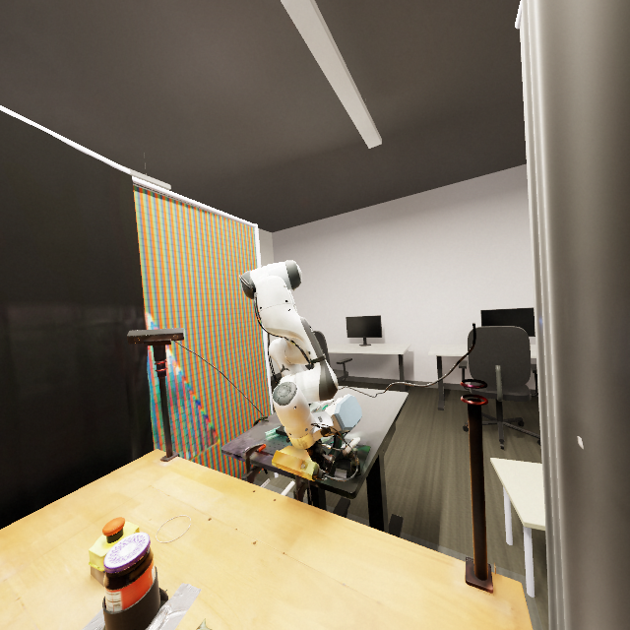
**Question:** Roughly how far is the point at column 536, row 531 from the black holder at column 121, row 621 in the actual scene? Answer in a sentence.
**Answer:** The distance is about 207.4 centimeters.

**Question:** How much distance separates the camera from the point at column 333, row 581? Tell me briefly.
**Answer:** Maybe 49.2 centimeters.

**Question:** What distance separates the black holder at column 121, row 621 from the camera? Answer in a sentence.
**Answer:** It's about 41.1 centimeters away.

**Question:** From the point at column 192, row 451, how far is the point at column 241, row 482? Answer in a sentence.
**Answer:** That's roughly 84.6 centimeters.

**Question:** Camera distance of the point at column 55, row 143? Tell me briefly.
**Answer:** About 90.3 centimeters from the camera.

**Question:** Could you estimate how far the point at column 536, row 531 is from the camera? Tell me briefly.
**Answer:** Roughly 146.0 centimeters from the viewpoint.

